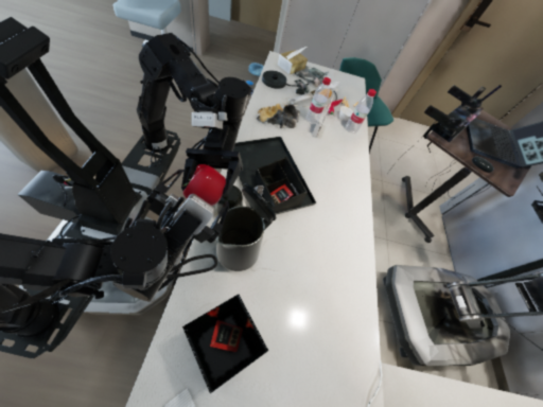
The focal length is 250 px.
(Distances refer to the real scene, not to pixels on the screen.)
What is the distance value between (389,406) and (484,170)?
1243 millimetres

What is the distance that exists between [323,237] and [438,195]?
1.369 metres

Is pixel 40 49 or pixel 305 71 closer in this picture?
pixel 40 49

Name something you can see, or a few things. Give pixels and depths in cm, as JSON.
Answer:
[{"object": "black divided box", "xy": [278, 174], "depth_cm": 91.0}, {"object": "clear water bottle", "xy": [367, 105], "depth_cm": 105.3}]

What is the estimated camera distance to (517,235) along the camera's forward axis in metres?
1.485

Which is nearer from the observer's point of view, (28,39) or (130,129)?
(28,39)

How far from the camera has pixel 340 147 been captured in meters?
1.113

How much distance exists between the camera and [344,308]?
28.82 inches

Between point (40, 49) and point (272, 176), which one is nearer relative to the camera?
point (40, 49)

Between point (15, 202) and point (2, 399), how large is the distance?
107.7 centimetres

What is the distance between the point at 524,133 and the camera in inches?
56.78

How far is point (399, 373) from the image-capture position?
66.6 cm

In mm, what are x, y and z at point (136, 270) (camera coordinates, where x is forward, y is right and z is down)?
(262, -143, 71)

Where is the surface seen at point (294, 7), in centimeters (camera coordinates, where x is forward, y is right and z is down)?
(182.5, 16.8, -144.5)

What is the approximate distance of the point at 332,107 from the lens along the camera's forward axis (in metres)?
1.215

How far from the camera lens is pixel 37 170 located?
64.29 inches

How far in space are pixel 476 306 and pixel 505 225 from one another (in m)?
0.730

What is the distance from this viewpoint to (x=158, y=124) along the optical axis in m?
0.889
